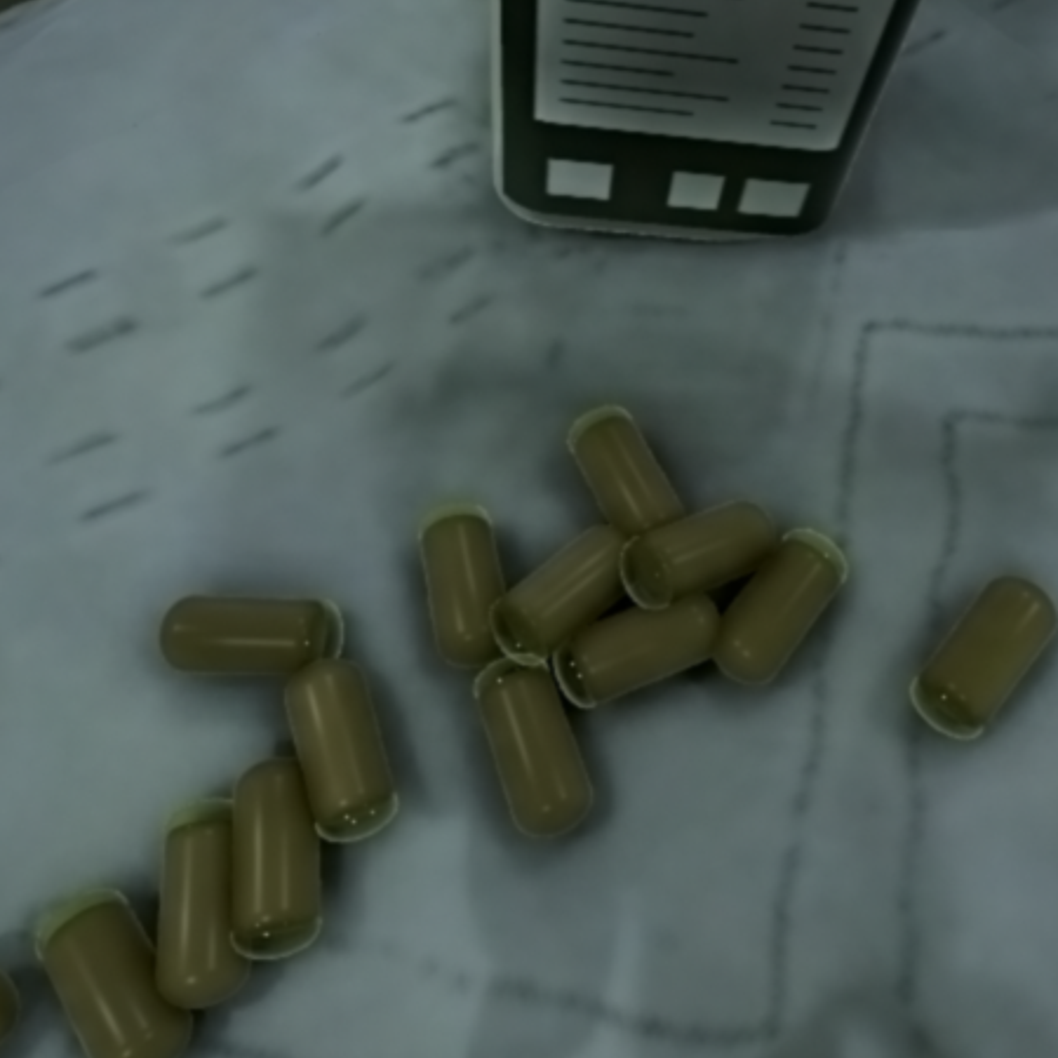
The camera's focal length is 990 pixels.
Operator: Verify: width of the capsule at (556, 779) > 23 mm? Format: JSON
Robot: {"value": false}
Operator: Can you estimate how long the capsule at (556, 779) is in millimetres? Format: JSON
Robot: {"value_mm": 27}
